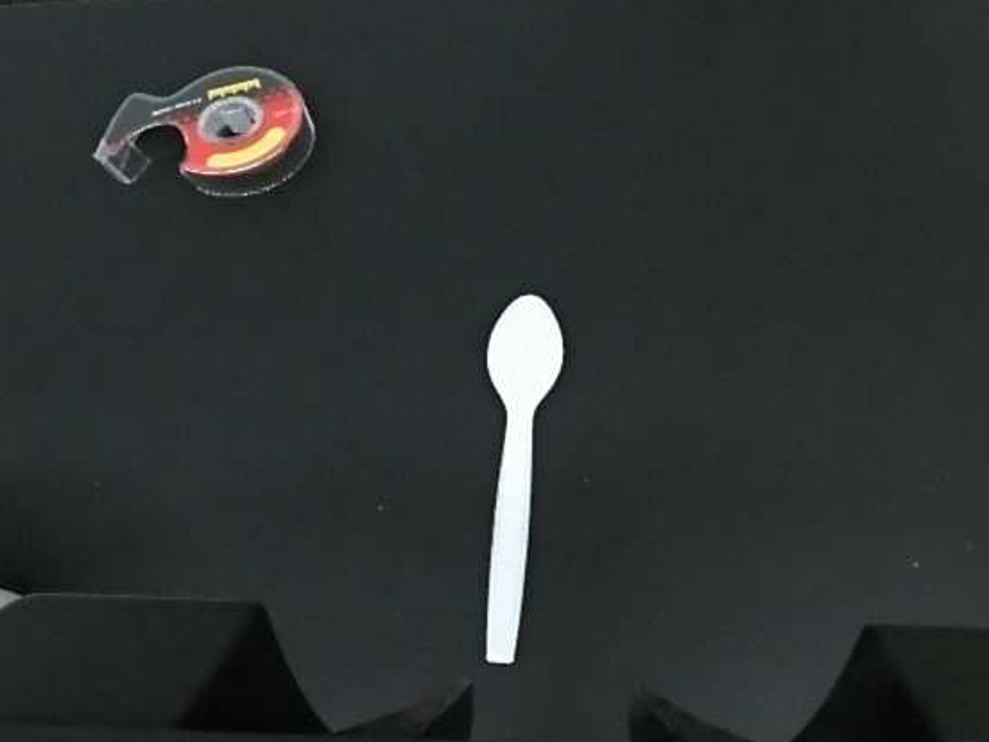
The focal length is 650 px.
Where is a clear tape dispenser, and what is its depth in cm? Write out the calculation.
Pixel: (244, 169)
Edge pixels: (104, 168), (307, 112)
Apparent size = √((307 - 104)² + (168 - 112)²) = 211 px
Real size ≈ 9.3 cm
Depth = focal length × real size / apparent size = 650 × 9.3 / 211 = 28.6 cm
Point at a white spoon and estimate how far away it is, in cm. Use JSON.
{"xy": [511, 361], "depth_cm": 25.8}
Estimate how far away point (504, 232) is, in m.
0.298
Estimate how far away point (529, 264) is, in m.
0.290
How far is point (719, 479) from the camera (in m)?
0.250
